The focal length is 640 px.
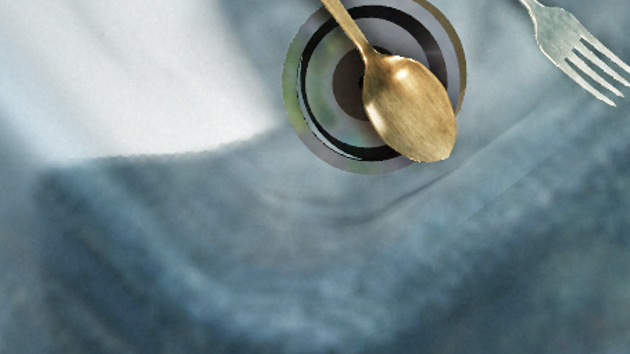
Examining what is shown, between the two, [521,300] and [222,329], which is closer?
[521,300]

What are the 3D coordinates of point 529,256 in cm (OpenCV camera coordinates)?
(10.2, 3.8, 29.7)

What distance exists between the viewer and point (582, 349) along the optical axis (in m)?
0.235

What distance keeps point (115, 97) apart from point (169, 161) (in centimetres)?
3.6

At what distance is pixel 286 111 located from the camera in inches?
12.19

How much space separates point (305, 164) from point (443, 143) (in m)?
0.070

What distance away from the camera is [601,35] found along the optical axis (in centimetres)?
32.4

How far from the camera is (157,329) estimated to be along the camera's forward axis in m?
0.275

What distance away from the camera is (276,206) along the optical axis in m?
0.317

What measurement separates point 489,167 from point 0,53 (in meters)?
0.229

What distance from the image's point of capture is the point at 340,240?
0.325 m

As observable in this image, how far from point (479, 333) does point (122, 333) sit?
0.144m

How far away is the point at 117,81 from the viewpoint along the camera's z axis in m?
0.294

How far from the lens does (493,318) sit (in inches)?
10.92

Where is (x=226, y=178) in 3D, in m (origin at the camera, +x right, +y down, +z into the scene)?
(-0.041, 0.000, 0.310)

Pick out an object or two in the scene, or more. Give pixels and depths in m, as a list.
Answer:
- spoon (423, 129): 0.321 m
